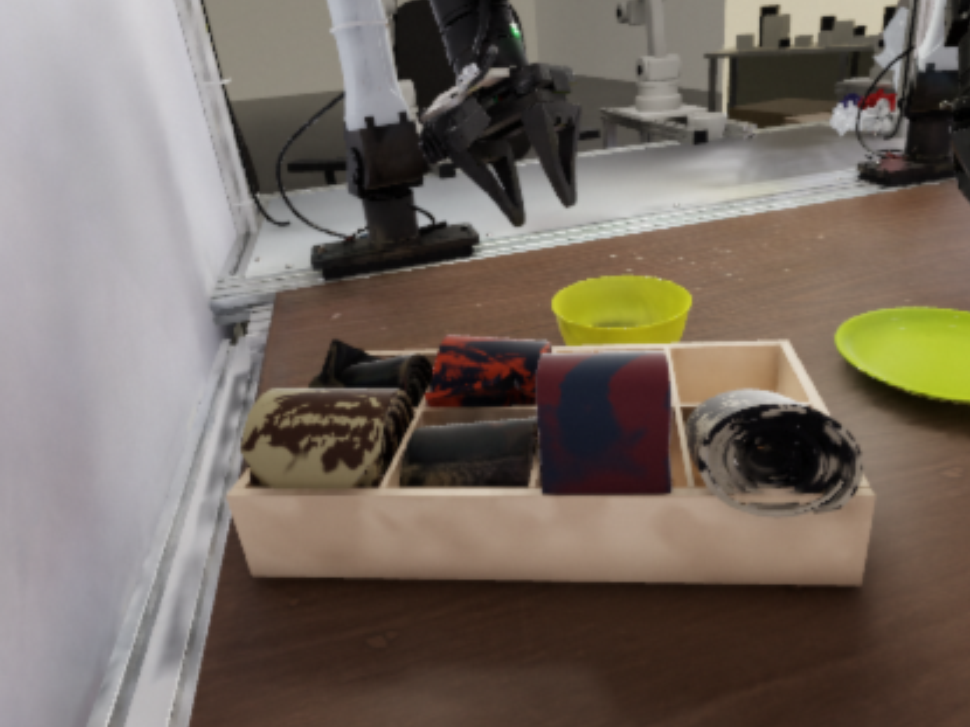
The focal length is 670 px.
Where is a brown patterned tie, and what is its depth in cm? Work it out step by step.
Location: (281, 421)
Edges: (328, 388), (328, 488)
Apparent size = 488 − 388 = 100 px
Actual size ≈ 5.3 cm
Distance = focal length × actual size ÷ apparent size = 670 × 5.3 ÷ 100 = 35.5 cm
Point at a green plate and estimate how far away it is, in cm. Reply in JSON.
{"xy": [922, 361], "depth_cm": 50.0}
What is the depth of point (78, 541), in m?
0.370
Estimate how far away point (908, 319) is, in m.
0.547
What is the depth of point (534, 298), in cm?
68.9
